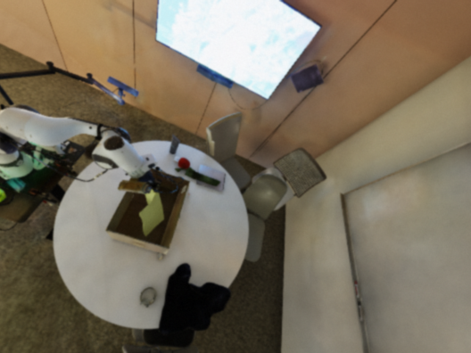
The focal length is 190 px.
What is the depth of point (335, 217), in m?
1.932
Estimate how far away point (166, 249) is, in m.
1.121
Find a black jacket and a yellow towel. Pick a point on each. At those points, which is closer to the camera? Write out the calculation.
Black jacket: at (185, 308), depth: about 113.0 cm
Yellow towel: at (150, 215), depth: about 101.8 cm
Compare the depths: 101.8 < 113.0
Answer: yellow towel
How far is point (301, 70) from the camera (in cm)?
169.8
